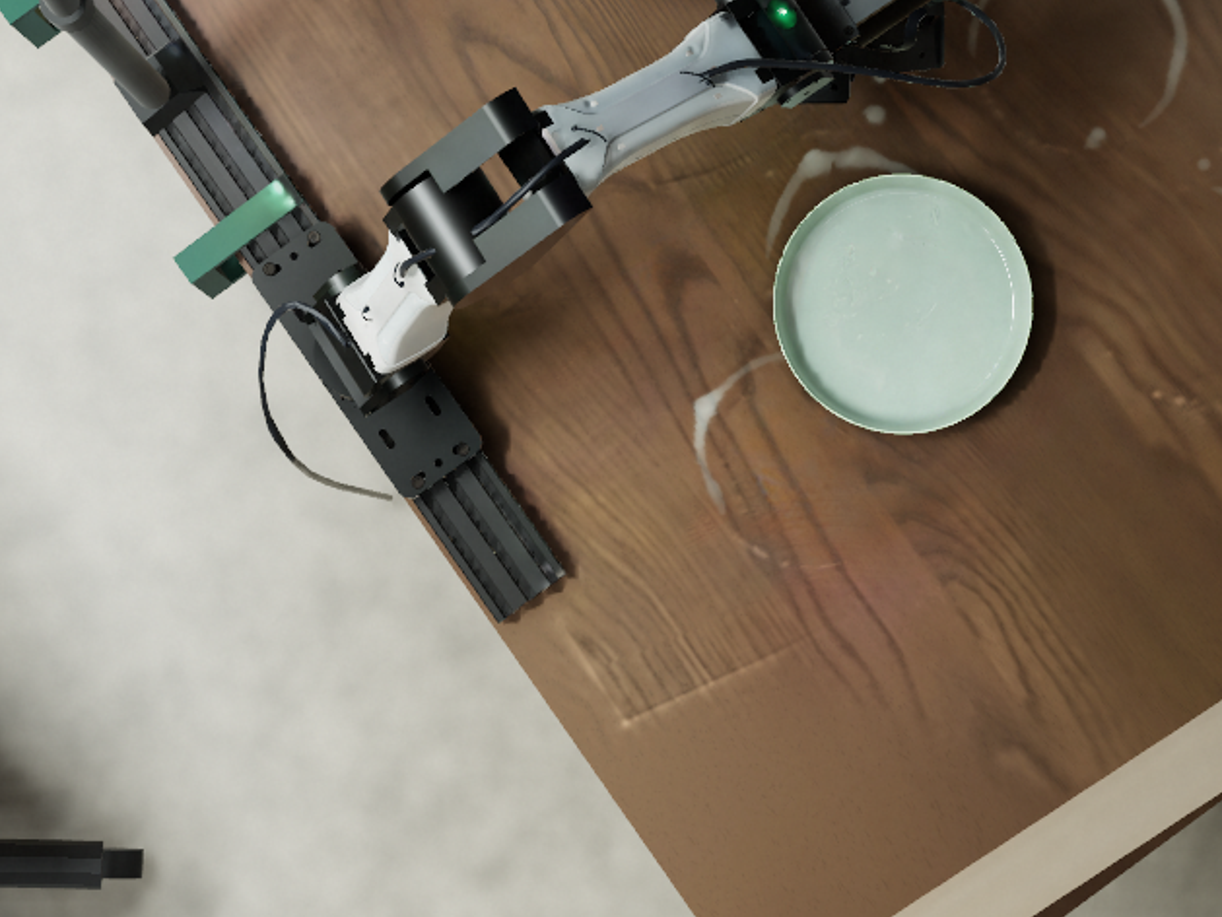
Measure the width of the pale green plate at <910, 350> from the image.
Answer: 18cm
